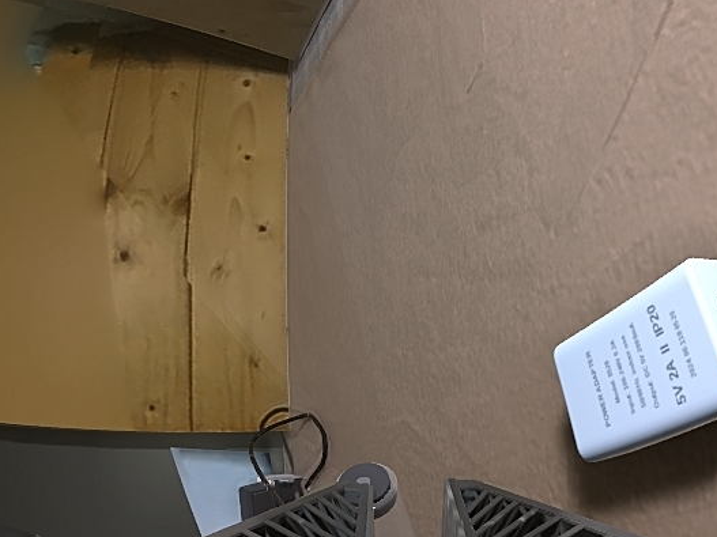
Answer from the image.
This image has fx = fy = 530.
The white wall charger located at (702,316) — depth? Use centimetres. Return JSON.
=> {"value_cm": 8.9}
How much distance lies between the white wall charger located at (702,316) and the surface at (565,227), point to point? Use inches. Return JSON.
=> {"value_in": 3.0}
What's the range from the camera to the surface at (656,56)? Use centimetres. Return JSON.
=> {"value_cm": 12.4}
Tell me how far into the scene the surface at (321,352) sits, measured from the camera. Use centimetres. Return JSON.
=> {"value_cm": 39.7}
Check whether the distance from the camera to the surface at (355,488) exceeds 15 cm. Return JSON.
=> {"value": false}
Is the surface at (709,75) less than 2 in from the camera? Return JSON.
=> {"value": false}
